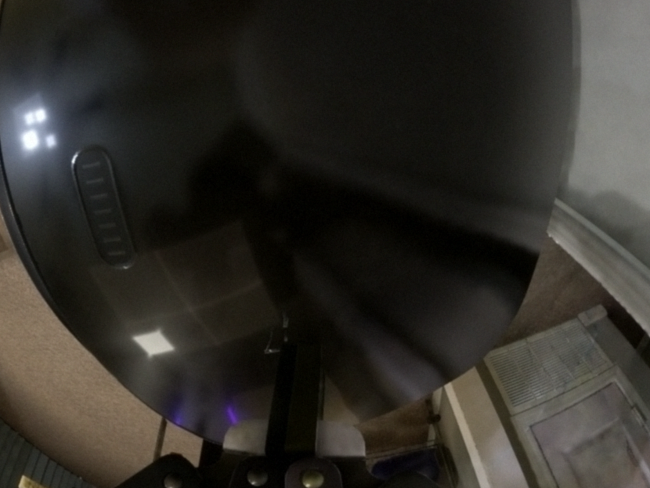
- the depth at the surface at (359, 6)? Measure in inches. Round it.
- Around 3 in.
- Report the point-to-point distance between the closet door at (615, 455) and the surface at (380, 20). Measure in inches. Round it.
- Around 55 in.
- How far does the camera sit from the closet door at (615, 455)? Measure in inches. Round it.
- Around 23 in.
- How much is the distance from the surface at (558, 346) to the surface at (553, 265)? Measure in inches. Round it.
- Around 16 in.
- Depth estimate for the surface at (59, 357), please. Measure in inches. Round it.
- Around 45 in.
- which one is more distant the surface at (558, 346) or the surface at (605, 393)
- The surface at (558, 346).
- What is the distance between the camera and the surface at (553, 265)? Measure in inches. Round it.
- Around 39 in.
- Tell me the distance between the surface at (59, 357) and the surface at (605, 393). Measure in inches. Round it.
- Around 98 in.
